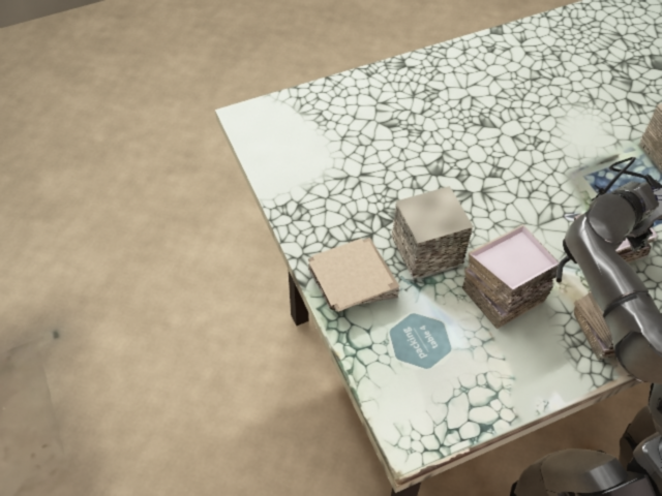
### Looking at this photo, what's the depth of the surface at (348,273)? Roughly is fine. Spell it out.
Fifty-six inches.

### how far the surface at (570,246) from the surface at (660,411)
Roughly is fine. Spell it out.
Eleven inches.

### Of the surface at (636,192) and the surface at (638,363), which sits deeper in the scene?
The surface at (636,192).

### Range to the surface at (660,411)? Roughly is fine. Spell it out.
Forty-six inches.

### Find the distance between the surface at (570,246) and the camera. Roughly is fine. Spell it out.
Forty-four inches.

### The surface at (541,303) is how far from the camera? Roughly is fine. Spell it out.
Fifty-seven inches.

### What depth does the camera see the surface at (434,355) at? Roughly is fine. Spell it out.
Fifty-four inches.

